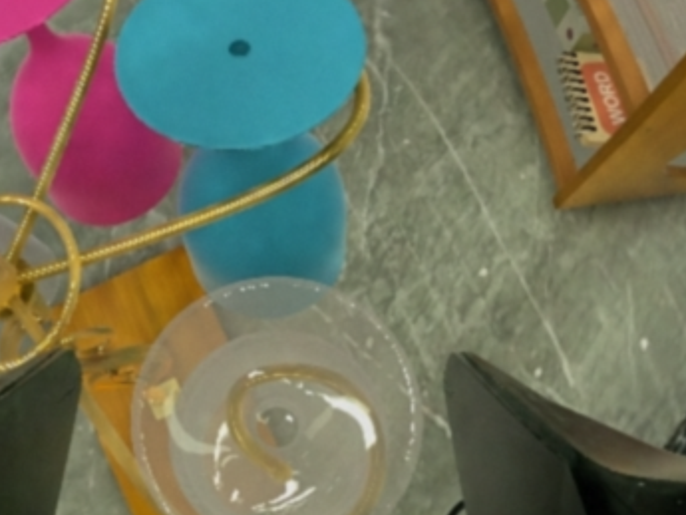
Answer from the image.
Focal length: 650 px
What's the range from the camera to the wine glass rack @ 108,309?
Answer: 472 millimeters.
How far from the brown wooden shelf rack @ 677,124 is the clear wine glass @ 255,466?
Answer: 385 millimeters.
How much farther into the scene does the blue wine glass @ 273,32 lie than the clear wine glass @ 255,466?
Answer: 44 millimeters.
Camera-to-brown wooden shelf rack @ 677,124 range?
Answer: 399 millimeters.
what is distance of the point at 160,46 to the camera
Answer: 182 millimeters.
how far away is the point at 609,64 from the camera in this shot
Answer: 418 millimeters.
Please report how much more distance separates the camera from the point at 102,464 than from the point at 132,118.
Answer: 176 millimeters.
